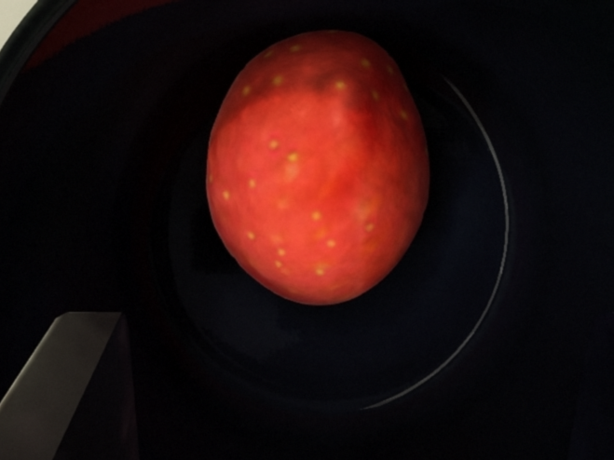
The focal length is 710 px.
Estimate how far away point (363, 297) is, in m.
0.18
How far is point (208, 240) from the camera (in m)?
0.18
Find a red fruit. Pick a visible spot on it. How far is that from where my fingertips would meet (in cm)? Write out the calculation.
Where the fingertips would meet: pixel (362, 394), depth ≈ 7.1 cm
Red fruit: pixel (340, 165), depth ≈ 12.9 cm
Forward = object depth - fingertip depth = 12.9 - 7.1 = 5.8 cm
Right of the fingertips ≈ 0.4 cm
Down from the fingertips ≈ -3.1 cm
Total distance = √(forward² + right² + down²) = √(5.8² + 0.4² + (-3.1)²) = 6.6 cm
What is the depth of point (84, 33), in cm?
10.9
